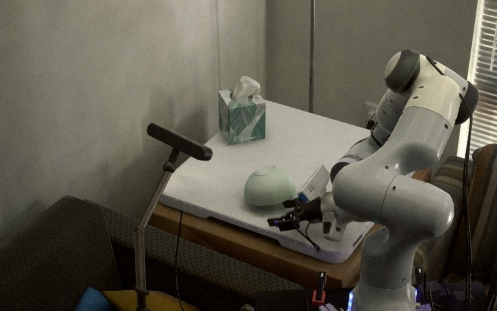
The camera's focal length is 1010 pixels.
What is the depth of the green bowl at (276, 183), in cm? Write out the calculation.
Real size ≈ 14.0 cm
Edge pixels: (244, 190), (293, 180)
Size in pixels = √((293 − 244)² + (190 − 180)²) = 50 px
Distance from the camera = focal length × real size ÷ size in pixels = 1010 × 14.0 ÷ 50 = 282.8 cm
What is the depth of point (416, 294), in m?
2.22
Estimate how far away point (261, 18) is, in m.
3.62
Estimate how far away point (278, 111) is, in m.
3.24
